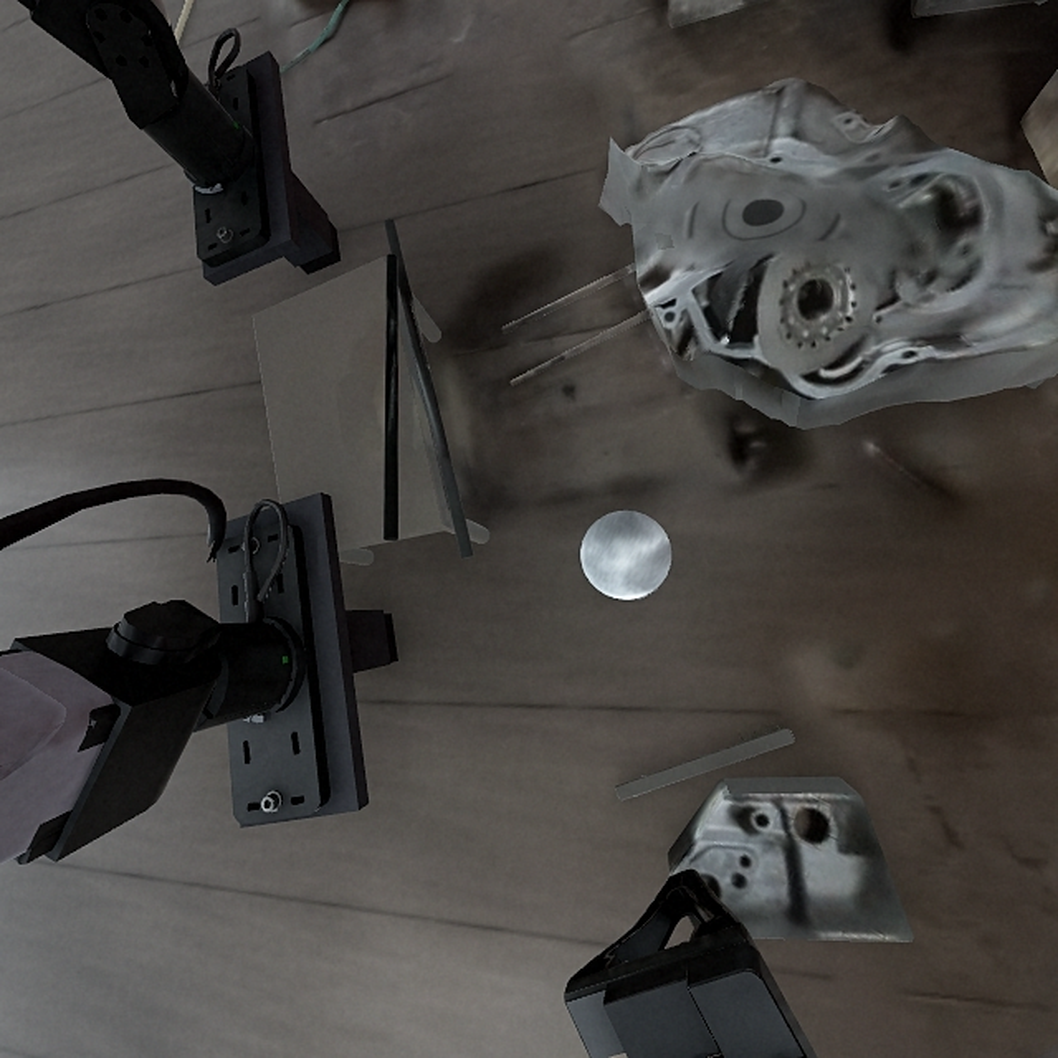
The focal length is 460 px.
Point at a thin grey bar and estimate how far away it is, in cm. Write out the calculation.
Position in the image: (645, 782)
Endpoints: (615, 789), (790, 730)
Apparent span = √((790 − 615)² + (789 − 730)²) = 185 px
Actual span ≈ 14.0 cm
Depth = focal length × actual span / apparent span = 460 × 14.0 / 185 = 34.8 cm
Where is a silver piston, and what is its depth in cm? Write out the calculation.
Position in the image: (638, 562)
Endpoints: (580, 555), (670, 555)
Apparent span = 670 − 580 = 90 px
Actual span ≈ 6.3 cm
Depth = focal length × actual span / apparent span = 460 × 6.3 / 90 = 32.2 cm
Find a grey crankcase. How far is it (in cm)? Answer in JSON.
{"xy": [767, 253], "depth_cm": 31.7}
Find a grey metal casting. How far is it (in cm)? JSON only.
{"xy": [787, 858], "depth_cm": 31.1}
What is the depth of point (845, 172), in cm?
34.0
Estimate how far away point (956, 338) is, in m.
0.289
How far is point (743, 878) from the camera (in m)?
0.315
